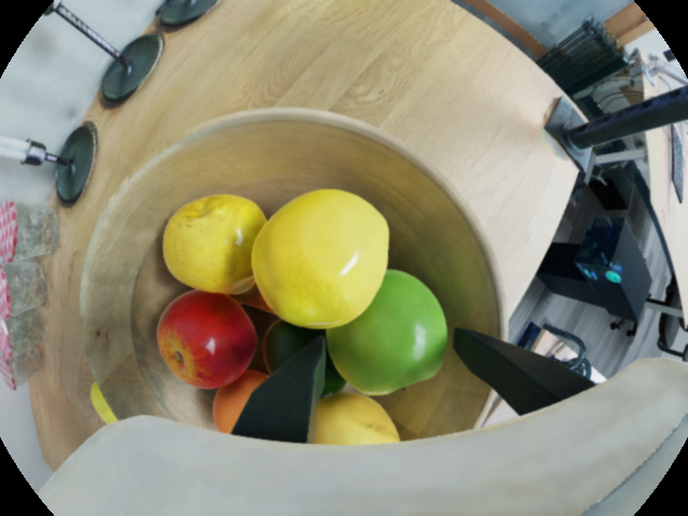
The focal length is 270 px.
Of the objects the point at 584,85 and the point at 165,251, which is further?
the point at 584,85

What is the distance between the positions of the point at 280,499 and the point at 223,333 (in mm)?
146

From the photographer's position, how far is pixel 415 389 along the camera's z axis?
7.96 inches

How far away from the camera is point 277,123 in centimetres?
13.3

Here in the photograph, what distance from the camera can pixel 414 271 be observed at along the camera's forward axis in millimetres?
192

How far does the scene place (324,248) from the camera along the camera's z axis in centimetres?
10.9

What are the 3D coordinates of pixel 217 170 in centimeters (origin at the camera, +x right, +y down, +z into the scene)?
(-8.3, -5.8, 15.6)

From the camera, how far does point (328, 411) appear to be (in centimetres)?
16.5

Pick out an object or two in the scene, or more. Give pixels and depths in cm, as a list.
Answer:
- black candle holder [133,55]: 21.3 cm
- clear jar [42,228]: 19.8 cm
- dark slatted rack [573,67]: 75.8 cm
- yellow fruit [218,252]: 13.7 cm
- yellow lemon [342,260]: 11.0 cm
- red apple [188,334]: 14.9 cm

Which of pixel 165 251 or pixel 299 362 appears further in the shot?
pixel 165 251

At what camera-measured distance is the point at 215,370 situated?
0.155 metres

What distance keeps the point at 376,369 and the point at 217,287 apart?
0.105m

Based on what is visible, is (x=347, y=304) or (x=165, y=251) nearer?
(x=347, y=304)

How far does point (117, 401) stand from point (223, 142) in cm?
22.3

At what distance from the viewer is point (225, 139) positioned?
13.7 cm

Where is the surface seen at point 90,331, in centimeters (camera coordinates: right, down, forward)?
(-19.6, 5.7, 13.5)

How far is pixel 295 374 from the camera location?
10.3cm

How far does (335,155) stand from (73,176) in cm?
38.6
